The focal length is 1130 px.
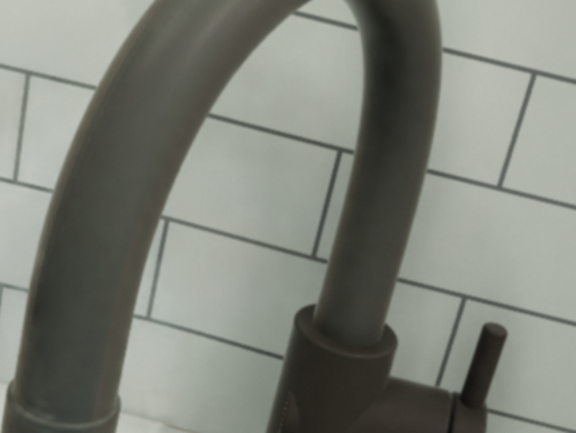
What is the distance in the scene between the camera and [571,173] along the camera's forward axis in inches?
13.46

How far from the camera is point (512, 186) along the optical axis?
13.60 inches

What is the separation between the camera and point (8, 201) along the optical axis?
1.197ft

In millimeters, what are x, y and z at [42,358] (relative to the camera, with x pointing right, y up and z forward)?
(-47, -27, 217)

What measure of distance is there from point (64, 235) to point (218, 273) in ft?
0.521

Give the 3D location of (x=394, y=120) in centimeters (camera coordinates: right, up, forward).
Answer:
(2.8, 2.5, 29.9)

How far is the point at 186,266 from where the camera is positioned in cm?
36.6

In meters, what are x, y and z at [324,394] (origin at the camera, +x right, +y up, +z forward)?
(0.010, -0.052, 0.329)

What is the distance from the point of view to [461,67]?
1.097 ft

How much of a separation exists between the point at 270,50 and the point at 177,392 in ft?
0.400

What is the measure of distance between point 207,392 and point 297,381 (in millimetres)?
58

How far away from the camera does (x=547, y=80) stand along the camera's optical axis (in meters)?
0.333

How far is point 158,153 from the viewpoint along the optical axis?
0.208m

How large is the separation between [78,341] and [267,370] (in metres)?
0.168

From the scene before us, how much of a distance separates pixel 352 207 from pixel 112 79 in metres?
0.122

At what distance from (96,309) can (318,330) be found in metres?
0.129

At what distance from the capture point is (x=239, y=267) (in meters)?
0.364

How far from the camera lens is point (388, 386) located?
0.340 m
